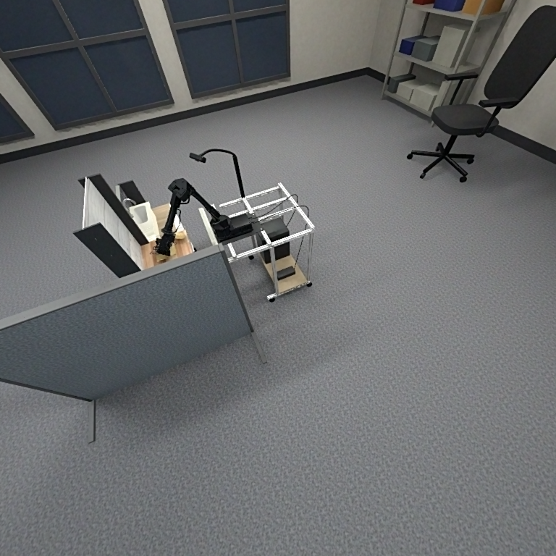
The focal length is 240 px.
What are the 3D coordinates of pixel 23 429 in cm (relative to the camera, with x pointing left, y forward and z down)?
(144.7, 138.8, 86.3)

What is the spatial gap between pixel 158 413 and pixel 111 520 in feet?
1.476

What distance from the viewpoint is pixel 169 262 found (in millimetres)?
935

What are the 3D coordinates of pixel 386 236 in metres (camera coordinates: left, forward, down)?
(-0.913, 2.060, -0.351)

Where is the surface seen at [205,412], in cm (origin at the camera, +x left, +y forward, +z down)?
(41.2, 138.2, 76.1)

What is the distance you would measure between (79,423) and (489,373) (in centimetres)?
236.2

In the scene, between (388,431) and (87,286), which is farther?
(87,286)

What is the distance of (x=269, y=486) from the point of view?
3.877ft

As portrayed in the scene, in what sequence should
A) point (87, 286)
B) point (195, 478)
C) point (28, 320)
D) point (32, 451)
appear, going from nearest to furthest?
1. point (28, 320)
2. point (195, 478)
3. point (32, 451)
4. point (87, 286)

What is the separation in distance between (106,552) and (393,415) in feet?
4.882

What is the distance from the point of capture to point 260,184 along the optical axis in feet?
8.479

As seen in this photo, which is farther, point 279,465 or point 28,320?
point 279,465

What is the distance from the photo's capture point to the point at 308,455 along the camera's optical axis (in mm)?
1242

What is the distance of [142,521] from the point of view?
3.730ft

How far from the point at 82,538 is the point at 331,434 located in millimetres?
1248

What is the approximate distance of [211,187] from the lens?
2609 millimetres

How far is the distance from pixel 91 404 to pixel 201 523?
888 millimetres

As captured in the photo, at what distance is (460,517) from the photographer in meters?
1.080

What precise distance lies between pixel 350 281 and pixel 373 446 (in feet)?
3.339

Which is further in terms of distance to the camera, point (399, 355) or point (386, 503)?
point (399, 355)

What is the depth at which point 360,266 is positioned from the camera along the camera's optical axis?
74.80 inches

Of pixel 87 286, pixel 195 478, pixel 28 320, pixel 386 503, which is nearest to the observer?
pixel 28 320

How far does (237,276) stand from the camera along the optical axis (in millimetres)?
1917
